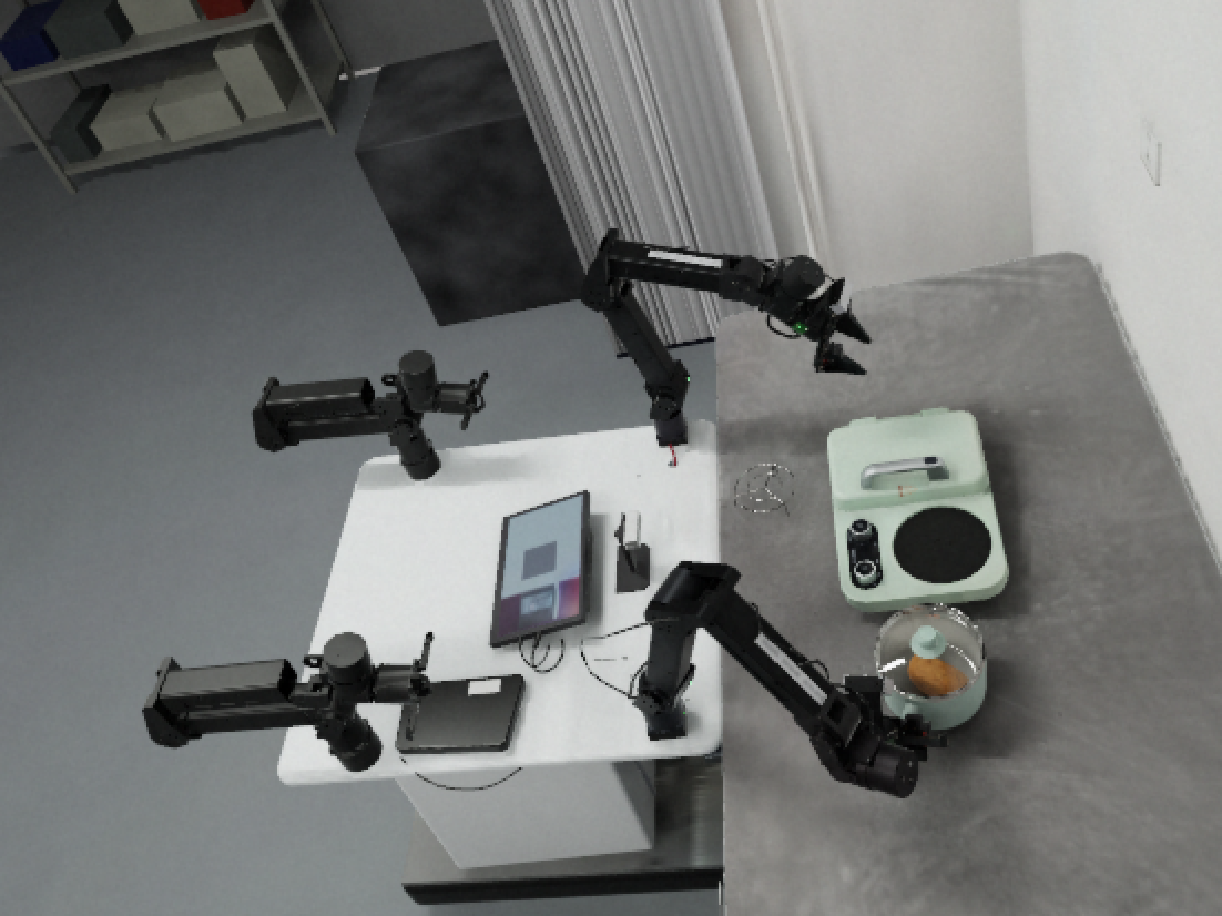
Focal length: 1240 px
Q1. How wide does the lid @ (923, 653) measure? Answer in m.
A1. roughly 0.16 m

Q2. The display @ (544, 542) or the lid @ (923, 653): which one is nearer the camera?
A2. The lid is closest.

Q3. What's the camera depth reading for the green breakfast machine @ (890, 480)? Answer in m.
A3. About 2.04 m from the camera.

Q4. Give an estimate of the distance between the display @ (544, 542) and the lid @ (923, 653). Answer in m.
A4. Best guess: 0.72 m.

